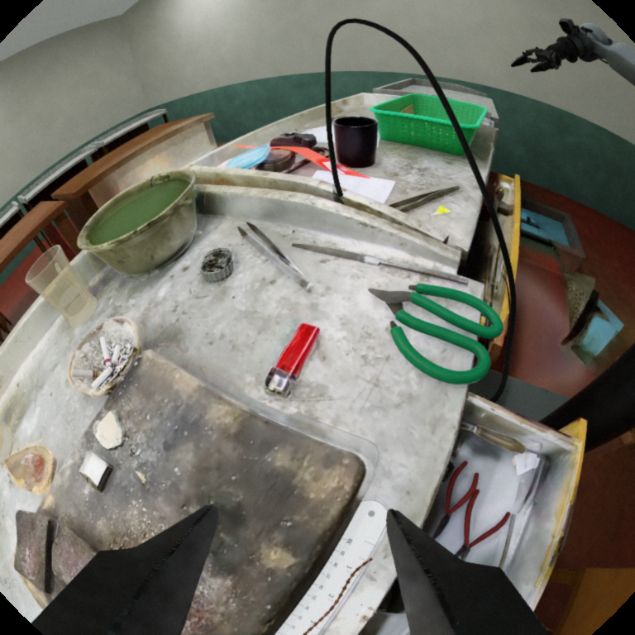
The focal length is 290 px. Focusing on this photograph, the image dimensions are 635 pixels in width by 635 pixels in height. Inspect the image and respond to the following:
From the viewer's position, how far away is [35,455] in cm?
18.2

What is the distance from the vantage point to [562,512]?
0.228 meters

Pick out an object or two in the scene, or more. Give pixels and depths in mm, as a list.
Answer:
- red lighter (298, 346): 251 mm
- green bowl (147, 235): 300 mm
- flat cream chunk (113, 436): 179 mm

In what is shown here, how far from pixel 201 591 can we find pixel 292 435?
0.132 metres

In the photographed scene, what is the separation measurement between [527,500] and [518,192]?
84.7 centimetres

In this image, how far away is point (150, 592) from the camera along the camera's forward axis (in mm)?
26

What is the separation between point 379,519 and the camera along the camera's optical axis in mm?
161

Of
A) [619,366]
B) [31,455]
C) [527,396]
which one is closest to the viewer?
[31,455]

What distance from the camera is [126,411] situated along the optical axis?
0.197m

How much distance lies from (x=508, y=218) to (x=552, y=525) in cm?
77.4

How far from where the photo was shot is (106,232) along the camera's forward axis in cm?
31.6

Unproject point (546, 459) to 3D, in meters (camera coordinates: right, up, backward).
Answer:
(0.401, -0.248, -0.349)

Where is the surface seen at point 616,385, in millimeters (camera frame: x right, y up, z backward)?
(482, -110, -277)

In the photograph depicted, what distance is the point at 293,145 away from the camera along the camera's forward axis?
1.768 ft

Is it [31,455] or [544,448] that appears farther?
[544,448]

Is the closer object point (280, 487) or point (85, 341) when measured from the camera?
point (280, 487)

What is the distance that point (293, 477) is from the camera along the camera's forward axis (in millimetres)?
162

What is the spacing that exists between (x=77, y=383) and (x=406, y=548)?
301 millimetres
